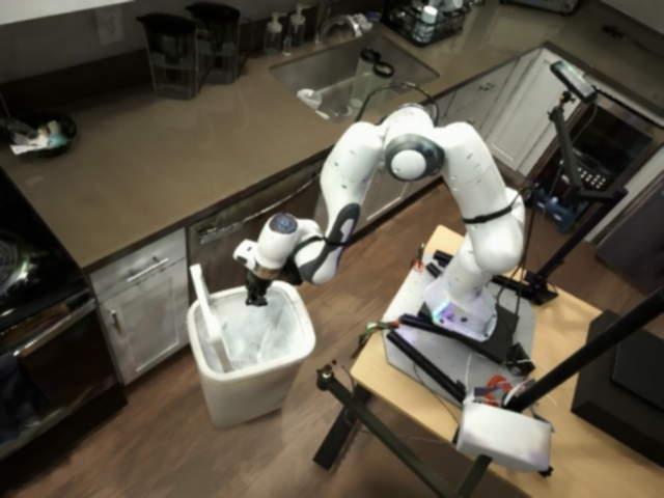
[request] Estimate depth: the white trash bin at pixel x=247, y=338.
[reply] roughly 1.74 meters
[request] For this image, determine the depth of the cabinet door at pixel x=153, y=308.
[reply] roughly 1.59 meters
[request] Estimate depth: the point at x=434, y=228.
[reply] roughly 2.85 meters
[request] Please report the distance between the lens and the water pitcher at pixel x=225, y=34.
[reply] roughly 1.62 meters
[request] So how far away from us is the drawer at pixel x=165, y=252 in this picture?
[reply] roughly 1.41 meters
